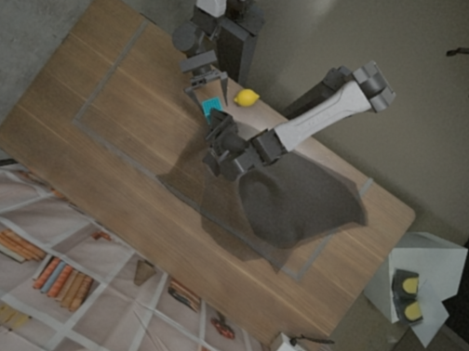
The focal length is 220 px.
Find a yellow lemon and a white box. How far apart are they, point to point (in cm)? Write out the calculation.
Yellow lemon: pixel (245, 96), depth ≈ 76.3 cm
White box: pixel (422, 259), depth ≈ 137.5 cm
Offset across the image ≈ 148.8 cm
Depth offset = 137.5 - 76.3 = 61.2 cm
Total distance = √(offset across the image² + depth offset²) = √(148.8² + 61.2²) = 160.9 cm
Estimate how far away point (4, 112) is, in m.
0.820
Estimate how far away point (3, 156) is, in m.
0.937
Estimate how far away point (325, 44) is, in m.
1.695
